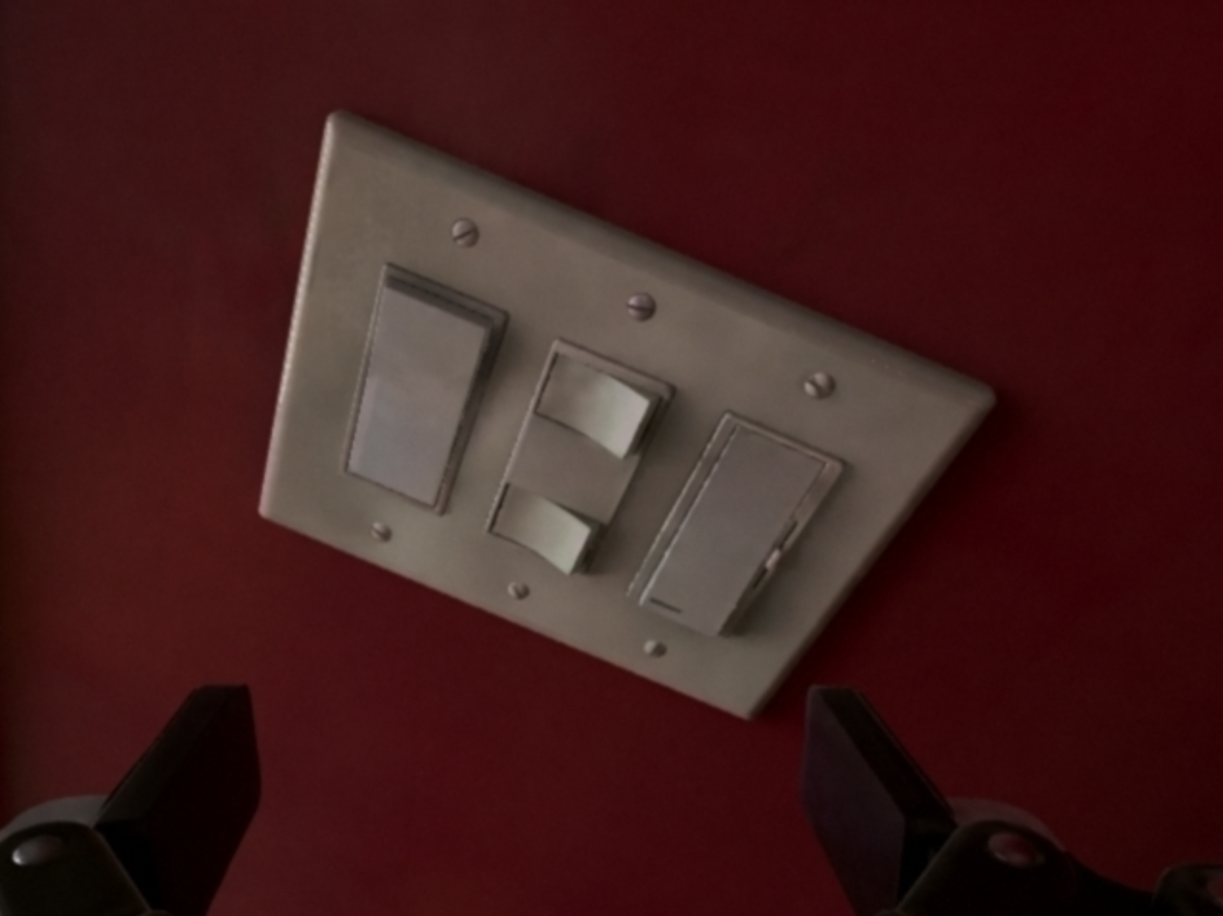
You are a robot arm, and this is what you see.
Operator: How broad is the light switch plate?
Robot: 0.168 m
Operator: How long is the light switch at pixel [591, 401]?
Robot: 0.028 m
